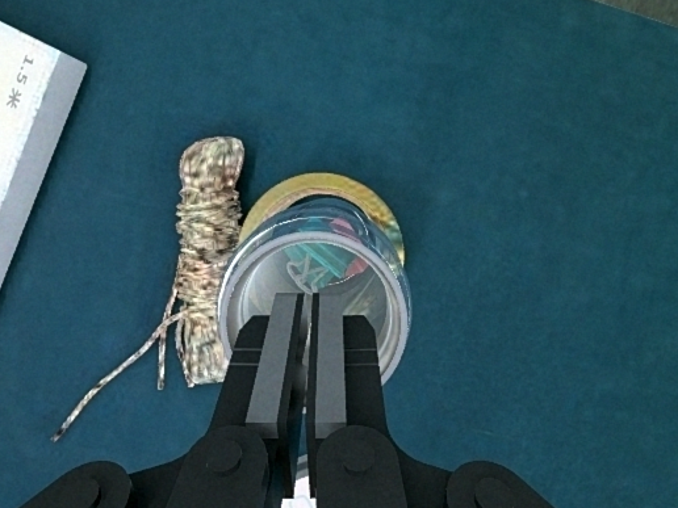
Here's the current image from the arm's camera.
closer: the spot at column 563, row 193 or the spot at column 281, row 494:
the spot at column 281, row 494
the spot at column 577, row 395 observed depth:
33.5 centimeters
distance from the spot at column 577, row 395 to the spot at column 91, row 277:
37.5 centimeters
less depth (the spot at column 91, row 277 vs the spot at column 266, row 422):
the spot at column 266, row 422
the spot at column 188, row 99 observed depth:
30.4 centimeters
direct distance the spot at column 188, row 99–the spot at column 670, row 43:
33.6 centimeters
